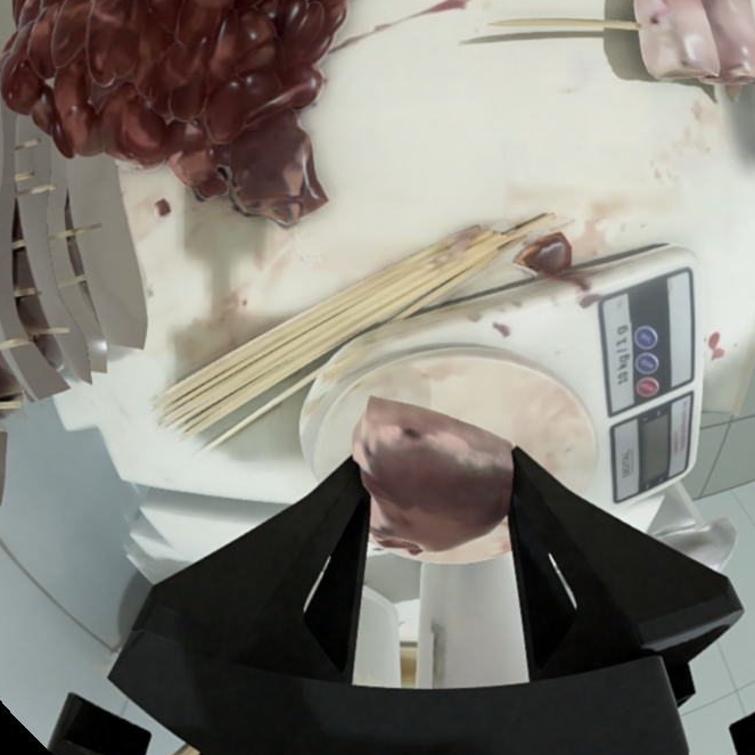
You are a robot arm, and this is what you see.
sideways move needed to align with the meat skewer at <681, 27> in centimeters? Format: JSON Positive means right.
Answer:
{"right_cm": 10.1}
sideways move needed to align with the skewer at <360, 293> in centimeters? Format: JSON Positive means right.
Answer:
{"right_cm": -3.6}
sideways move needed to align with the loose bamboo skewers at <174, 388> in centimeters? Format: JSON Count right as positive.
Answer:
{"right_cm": -16.6}
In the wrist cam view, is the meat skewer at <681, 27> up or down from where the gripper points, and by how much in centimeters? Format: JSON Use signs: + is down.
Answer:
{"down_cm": -15.4}
